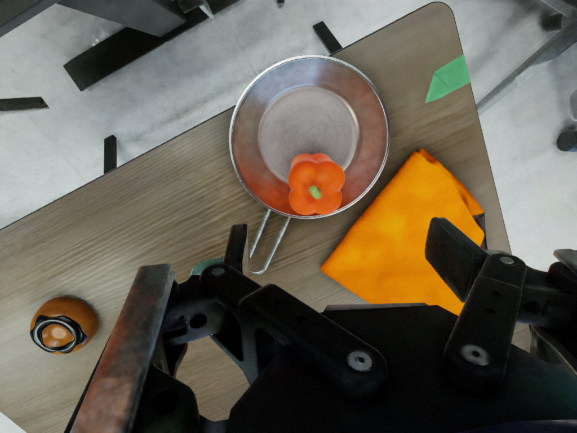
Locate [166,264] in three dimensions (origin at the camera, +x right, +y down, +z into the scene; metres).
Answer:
(-0.040, 0.016, 0.111)

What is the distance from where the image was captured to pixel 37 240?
0.329 meters

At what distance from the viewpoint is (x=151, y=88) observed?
926mm

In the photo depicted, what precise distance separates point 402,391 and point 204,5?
43.8cm

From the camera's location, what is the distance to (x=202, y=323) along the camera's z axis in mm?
104

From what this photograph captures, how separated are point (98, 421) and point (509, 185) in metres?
1.264

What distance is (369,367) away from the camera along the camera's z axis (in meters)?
0.071

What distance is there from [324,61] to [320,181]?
93mm

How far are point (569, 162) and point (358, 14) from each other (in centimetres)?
80.7

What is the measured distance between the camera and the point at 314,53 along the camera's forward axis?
2.955 ft

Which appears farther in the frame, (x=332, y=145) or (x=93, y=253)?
(x=93, y=253)

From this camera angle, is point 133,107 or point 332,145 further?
point 133,107

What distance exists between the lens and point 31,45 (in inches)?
34.42

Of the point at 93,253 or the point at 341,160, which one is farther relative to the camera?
the point at 93,253

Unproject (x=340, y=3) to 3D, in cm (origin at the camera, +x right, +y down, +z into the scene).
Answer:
(13.1, -54.2, 85.6)

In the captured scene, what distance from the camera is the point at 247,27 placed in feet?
2.861

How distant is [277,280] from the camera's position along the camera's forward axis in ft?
1.190

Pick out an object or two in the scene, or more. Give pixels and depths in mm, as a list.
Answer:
- office chair (568, 38): 777 mm
- orange bell pepper (305, 195): 264 mm
- silver frying pan (276, 118): 295 mm
- orange brown round toy (71, 317): 338 mm
